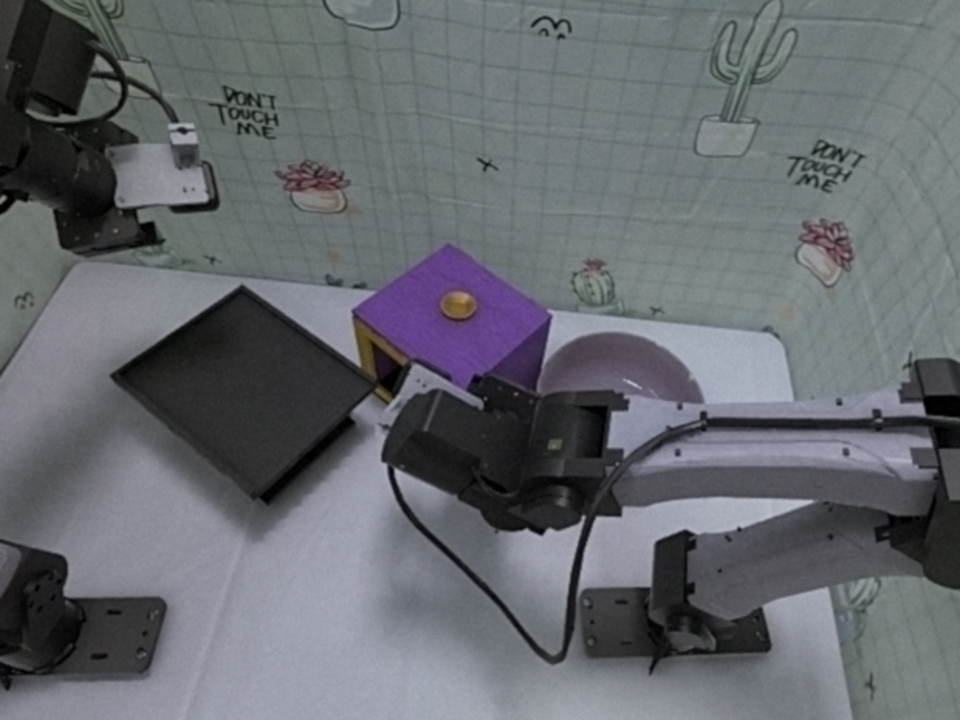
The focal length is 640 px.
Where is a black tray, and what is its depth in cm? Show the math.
Position in the image: (214, 401)
Edge pixels: (181, 326), (327, 450)
Size in the image = sqrt((327 - 181)^2 + (450 - 326)^2) = 192 px
Physical size: about 21.8 cm
Depth = focal length * physical size / size in the image = 640 * 21.8 / 192 = 72.7 cm
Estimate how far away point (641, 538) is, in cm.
74.9
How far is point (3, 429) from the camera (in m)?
0.753
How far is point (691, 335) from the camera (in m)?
0.946
